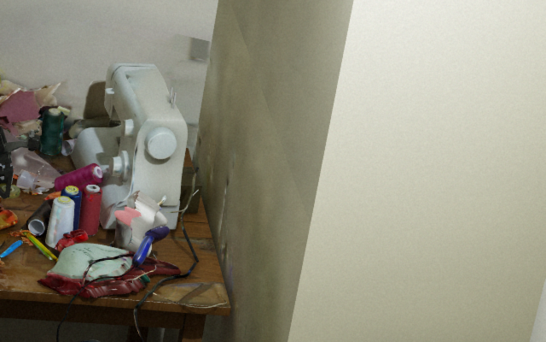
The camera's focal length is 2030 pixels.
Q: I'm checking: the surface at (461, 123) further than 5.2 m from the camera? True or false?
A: False.
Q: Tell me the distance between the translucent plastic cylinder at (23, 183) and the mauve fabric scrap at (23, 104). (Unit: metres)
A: 0.25 m.
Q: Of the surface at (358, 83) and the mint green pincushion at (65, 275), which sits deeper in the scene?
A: The mint green pincushion at (65, 275).
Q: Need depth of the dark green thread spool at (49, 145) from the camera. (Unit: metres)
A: 4.86 m.
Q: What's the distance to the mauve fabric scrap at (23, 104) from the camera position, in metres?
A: 4.83 m.
